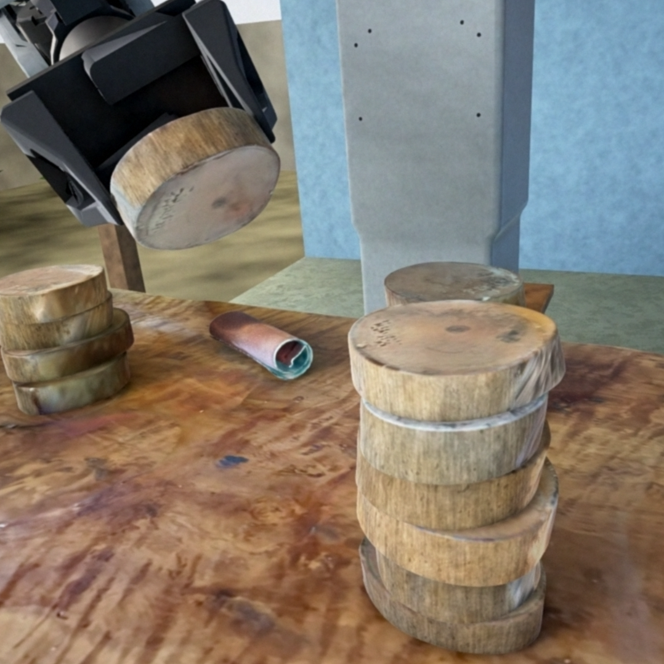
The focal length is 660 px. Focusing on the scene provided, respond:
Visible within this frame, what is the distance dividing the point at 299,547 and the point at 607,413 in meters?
0.21

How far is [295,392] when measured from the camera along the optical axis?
1.482 ft

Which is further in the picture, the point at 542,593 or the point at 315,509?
the point at 315,509

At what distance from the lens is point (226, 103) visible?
372 mm

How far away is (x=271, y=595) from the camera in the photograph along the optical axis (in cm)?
27.9

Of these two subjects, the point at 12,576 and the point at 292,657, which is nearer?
the point at 292,657

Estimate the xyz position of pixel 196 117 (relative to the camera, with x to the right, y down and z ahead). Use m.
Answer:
(-0.053, -0.084, 0.265)

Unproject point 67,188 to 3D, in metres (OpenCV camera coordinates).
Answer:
(-0.131, -0.072, 0.336)

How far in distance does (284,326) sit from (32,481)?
246 millimetres

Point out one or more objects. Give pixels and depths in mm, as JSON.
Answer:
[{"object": "wood slice", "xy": [480, 347], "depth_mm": 220}]

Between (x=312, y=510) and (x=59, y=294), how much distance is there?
229 mm

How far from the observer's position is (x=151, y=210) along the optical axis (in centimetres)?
26.7

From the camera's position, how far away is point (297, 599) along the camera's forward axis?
10.84 inches

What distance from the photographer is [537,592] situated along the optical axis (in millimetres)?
243

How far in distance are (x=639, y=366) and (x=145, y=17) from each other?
36.7 cm

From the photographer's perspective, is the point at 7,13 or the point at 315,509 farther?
the point at 7,13

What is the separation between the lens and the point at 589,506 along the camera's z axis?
1.027 ft

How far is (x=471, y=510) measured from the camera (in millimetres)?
219
